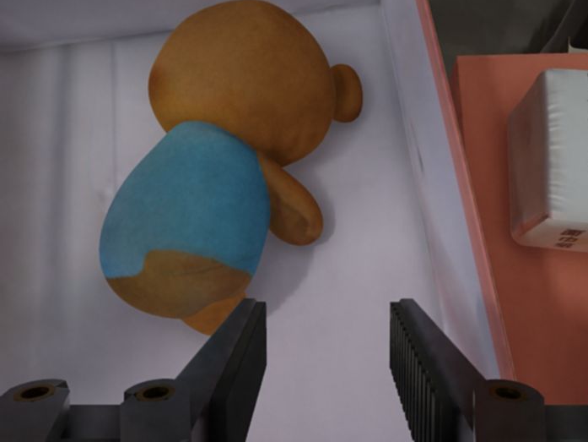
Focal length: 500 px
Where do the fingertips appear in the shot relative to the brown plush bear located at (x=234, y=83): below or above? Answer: below
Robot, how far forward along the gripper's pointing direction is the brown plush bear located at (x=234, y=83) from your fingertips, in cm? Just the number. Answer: 12.4
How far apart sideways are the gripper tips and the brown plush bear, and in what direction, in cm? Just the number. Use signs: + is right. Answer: -4.9
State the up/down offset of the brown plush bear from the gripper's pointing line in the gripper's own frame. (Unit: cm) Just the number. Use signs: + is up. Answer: +9.4
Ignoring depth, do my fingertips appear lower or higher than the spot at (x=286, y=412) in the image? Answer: higher
